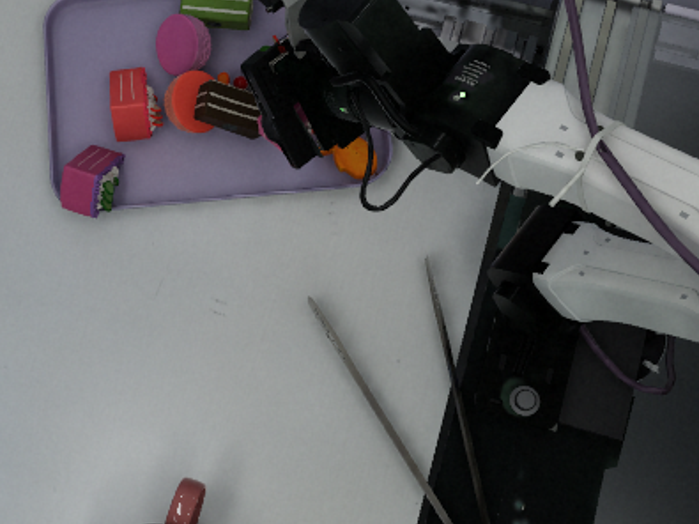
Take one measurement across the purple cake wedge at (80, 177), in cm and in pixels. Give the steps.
Actual size ~ 4.7 cm
Endpoints: (61, 172), (113, 186)
Size in pixels = sqrt((113 - 61)**2 + (186 - 172)**2) = 54 px
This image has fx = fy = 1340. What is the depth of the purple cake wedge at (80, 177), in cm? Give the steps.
Distance = focal length * actual size / size in pixels = 1340 * 4.7 / 54 = 116.6 cm
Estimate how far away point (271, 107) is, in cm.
103.9
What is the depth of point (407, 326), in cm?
117.2
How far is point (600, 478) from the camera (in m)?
1.115
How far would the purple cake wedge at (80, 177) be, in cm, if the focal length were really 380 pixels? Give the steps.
Distance = focal length * actual size / size in pixels = 380 * 4.7 / 54 = 33.1 cm
